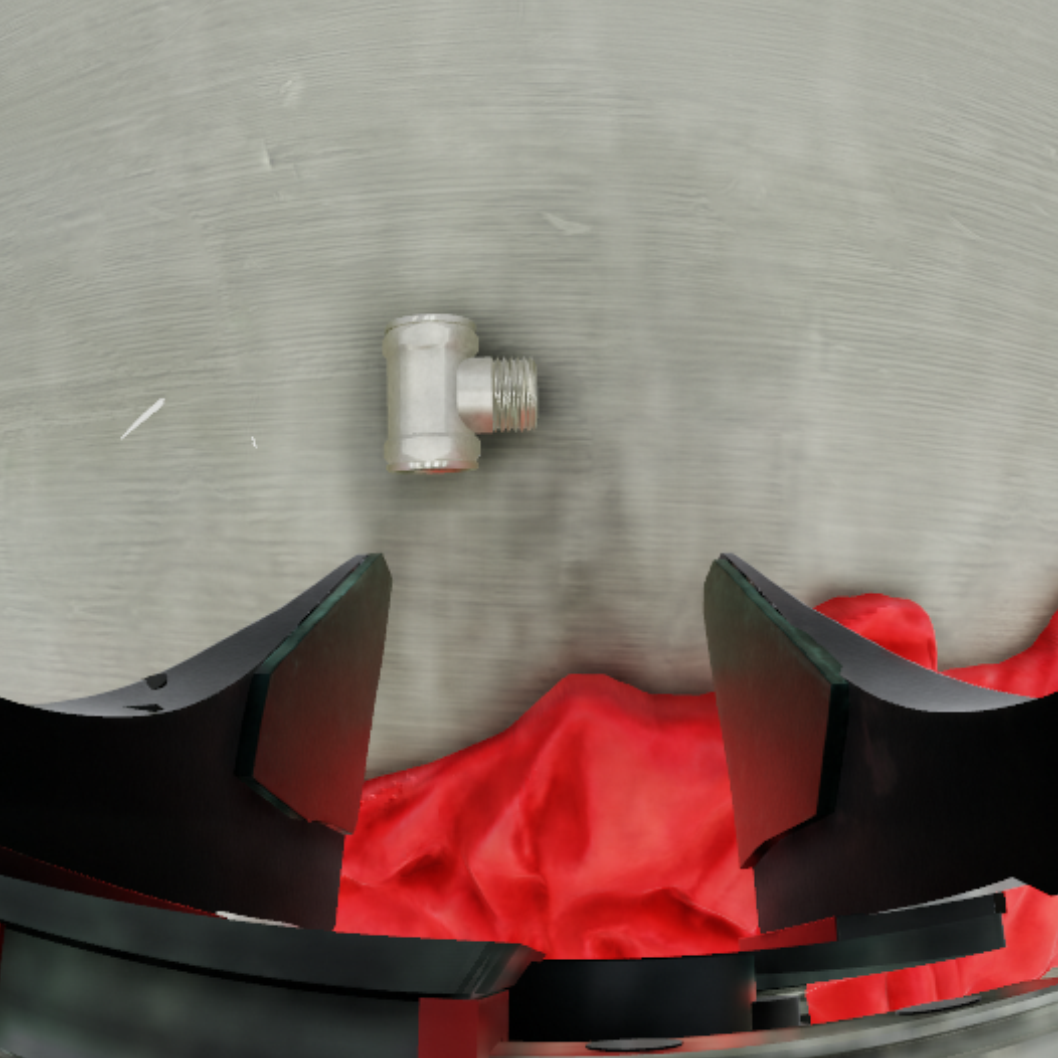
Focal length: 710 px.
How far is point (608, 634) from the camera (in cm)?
20.9
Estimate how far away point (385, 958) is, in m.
0.028
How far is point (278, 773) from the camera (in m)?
0.091
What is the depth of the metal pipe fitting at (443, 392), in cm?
19.2
